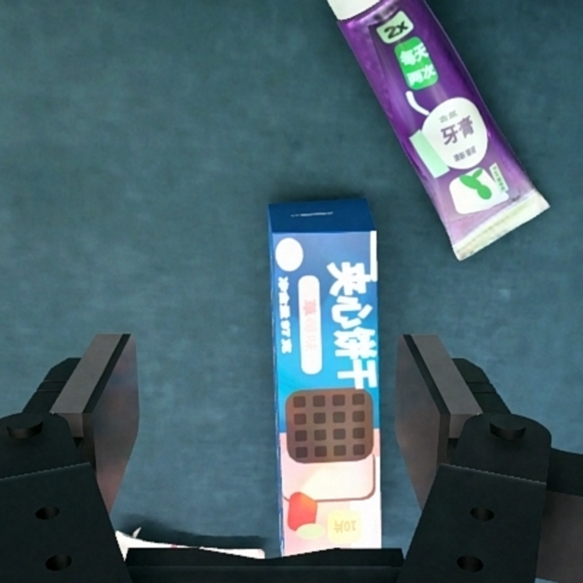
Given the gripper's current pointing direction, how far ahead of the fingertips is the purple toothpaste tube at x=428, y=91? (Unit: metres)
0.225 m.

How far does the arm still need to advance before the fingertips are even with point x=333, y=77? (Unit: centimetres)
25.2 cm.

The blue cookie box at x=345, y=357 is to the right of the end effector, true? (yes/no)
Yes.

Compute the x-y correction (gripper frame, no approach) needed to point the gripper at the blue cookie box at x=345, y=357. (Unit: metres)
Right: 0.037 m, down: 0.084 m.

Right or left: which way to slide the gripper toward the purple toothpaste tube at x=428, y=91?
Right.

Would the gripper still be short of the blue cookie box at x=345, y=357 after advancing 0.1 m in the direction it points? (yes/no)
Yes.

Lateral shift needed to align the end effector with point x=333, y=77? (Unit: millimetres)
Right: 31 mm.

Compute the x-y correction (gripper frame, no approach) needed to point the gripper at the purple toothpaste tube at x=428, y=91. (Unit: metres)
Right: 0.071 m, up: 0.040 m.

